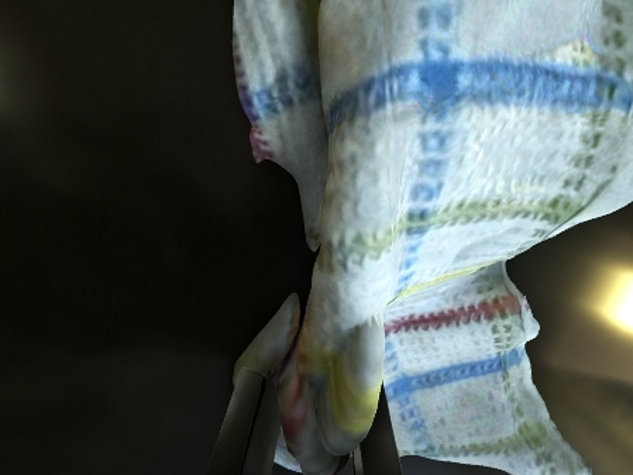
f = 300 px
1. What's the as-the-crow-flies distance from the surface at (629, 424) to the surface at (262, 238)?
~0.228 metres.
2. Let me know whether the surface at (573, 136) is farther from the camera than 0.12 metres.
No.
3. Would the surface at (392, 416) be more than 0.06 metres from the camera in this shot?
Yes.
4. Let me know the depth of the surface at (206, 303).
~0.099 metres.
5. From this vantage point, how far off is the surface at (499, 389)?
~0.115 metres.
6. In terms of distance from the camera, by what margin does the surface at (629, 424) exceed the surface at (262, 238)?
~0.063 metres.
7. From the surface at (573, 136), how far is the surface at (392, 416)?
~0.113 metres.
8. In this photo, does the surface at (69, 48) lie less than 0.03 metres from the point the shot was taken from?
No.
